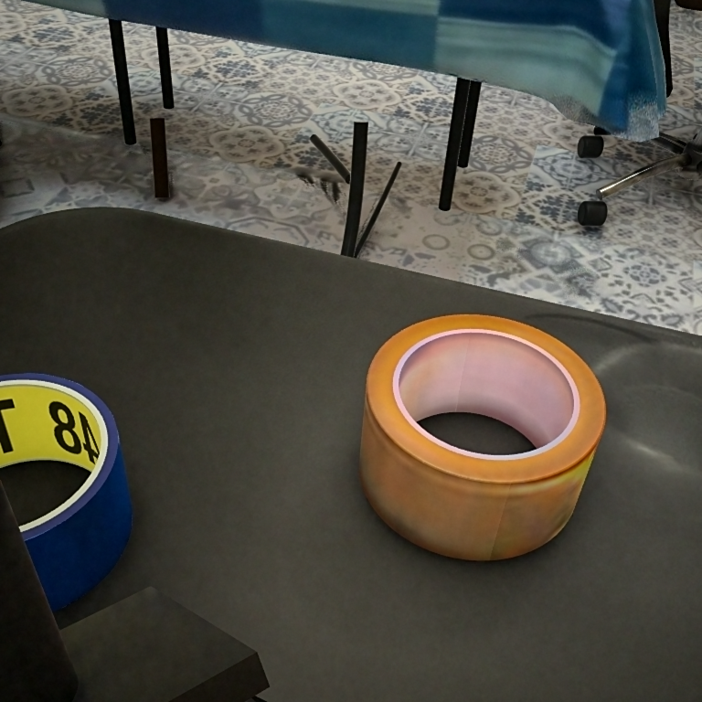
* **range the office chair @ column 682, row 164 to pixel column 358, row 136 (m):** 0.859
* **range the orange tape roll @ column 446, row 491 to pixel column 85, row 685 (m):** 0.208
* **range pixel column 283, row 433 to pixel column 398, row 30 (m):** 0.745
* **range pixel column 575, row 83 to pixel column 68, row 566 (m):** 0.826
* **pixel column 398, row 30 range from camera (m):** 1.012
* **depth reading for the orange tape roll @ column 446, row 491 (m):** 0.331
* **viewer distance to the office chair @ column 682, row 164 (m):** 1.873
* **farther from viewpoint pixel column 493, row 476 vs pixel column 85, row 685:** pixel column 493, row 476
